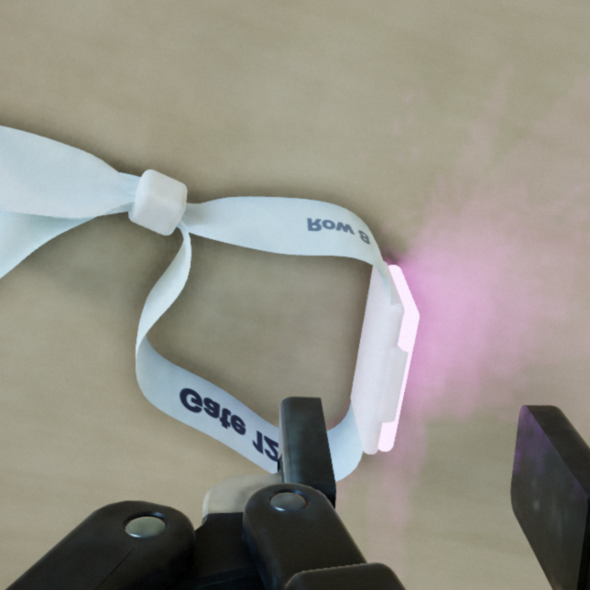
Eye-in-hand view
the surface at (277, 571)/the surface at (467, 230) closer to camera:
surface at (277, 571)
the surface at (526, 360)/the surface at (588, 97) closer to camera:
surface at (588, 97)
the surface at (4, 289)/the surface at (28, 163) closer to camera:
surface at (28, 163)
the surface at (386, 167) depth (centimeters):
19.8
